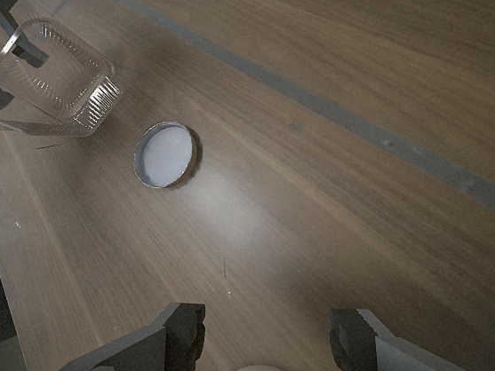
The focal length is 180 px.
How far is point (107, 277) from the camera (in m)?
0.227
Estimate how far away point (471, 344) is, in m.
0.129
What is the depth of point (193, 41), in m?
0.273
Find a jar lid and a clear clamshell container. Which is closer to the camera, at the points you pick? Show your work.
Jar lid: pixel (157, 155), depth ≈ 24.2 cm
Clear clamshell container: pixel (10, 94), depth ≈ 18.1 cm
Depths: 18.1 < 24.2
Closer: clear clamshell container
